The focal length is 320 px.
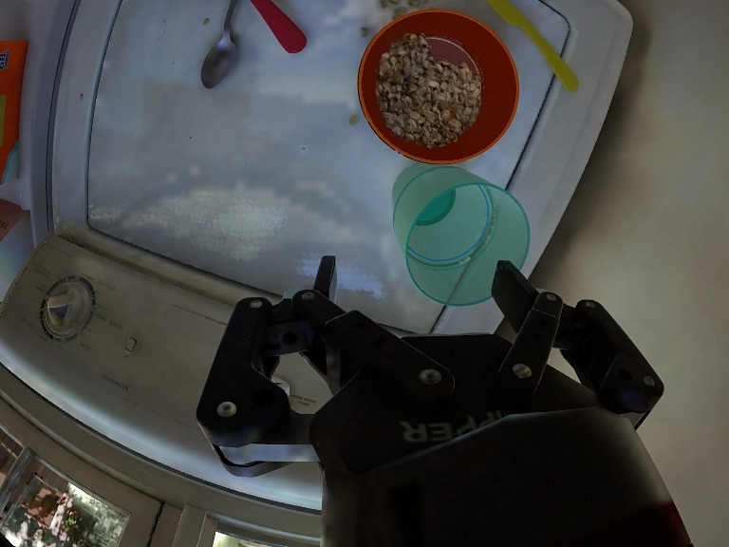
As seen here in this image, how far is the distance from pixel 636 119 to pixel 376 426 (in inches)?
18.32

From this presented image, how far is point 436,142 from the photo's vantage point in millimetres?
240

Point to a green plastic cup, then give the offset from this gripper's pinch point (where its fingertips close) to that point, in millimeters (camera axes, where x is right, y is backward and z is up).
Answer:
[460, 228], offset (62, -115, 37)

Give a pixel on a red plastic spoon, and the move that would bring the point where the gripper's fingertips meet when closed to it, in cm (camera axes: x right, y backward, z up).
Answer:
(276, 17), offset (-10.9, -4.5, 23.0)

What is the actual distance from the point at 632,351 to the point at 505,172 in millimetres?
265

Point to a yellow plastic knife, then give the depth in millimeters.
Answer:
(519, 20), 219 millimeters

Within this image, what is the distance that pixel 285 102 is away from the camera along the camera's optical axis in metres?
0.264

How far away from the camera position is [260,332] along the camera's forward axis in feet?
0.320

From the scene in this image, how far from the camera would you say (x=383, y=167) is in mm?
297

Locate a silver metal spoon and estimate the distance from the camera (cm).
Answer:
(219,56), 23.5 cm

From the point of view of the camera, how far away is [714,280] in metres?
0.152

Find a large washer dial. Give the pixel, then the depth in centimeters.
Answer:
[62, 321], 25.0 centimeters

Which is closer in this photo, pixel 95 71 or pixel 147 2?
pixel 147 2

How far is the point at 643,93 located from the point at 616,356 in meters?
0.421

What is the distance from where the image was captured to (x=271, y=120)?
0.272 metres

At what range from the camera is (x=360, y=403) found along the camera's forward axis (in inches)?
2.90

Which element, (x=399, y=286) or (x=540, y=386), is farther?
(x=399, y=286)

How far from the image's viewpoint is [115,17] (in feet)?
0.665

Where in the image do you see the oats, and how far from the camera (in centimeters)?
(428, 138), 23.7 centimeters

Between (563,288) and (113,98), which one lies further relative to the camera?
(563,288)

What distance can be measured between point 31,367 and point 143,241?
0.229 meters

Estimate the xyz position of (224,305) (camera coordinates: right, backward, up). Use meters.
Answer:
(-0.167, -0.351, -0.038)

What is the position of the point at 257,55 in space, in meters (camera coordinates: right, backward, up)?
(-0.102, -0.241, 0.209)
